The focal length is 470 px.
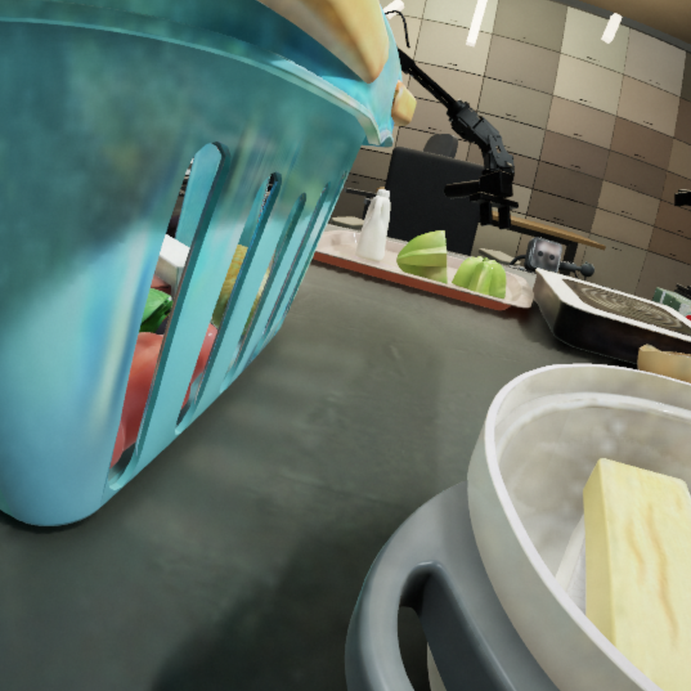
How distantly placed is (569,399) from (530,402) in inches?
0.58

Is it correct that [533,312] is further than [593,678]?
Yes

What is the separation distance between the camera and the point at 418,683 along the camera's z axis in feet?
0.26

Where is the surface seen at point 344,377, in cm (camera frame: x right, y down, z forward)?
(-0.1, 1.4, 20.8)

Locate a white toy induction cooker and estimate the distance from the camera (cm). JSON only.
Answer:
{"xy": [564, 299], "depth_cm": 30.3}

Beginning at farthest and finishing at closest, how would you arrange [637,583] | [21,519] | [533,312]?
[533,312], [21,519], [637,583]

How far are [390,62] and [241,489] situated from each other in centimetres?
12.8

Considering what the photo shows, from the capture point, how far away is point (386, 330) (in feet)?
0.91

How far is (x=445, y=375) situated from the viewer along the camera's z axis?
23.2 cm

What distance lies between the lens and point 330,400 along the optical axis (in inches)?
7.35

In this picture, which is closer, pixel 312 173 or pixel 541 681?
pixel 541 681

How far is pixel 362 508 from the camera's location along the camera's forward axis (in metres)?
0.13

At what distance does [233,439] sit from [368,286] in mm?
234

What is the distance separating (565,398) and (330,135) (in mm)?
99

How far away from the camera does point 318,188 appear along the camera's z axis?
150 millimetres

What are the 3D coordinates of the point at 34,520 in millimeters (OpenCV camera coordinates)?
(-72, 42, 88)

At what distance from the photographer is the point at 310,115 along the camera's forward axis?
0.344 ft

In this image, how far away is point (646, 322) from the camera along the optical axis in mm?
292
